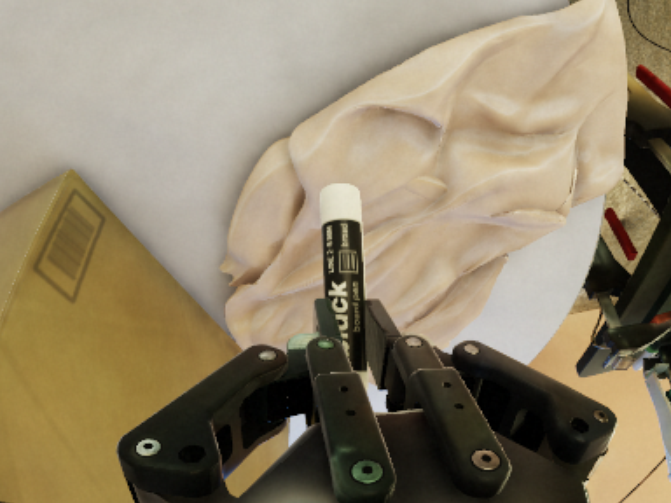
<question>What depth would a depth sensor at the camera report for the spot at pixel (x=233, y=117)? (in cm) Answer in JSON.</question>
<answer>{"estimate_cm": 23.6}</answer>
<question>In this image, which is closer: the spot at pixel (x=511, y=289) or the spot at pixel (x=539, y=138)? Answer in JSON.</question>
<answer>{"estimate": "spot at pixel (x=539, y=138)"}</answer>
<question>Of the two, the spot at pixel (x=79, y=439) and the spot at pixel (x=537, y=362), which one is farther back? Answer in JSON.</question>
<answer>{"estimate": "spot at pixel (x=537, y=362)"}</answer>
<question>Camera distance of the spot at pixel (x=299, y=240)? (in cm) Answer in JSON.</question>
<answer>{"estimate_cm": 31.1}</answer>
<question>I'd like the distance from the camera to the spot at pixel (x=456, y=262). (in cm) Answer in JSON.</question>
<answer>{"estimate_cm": 34.2}</answer>
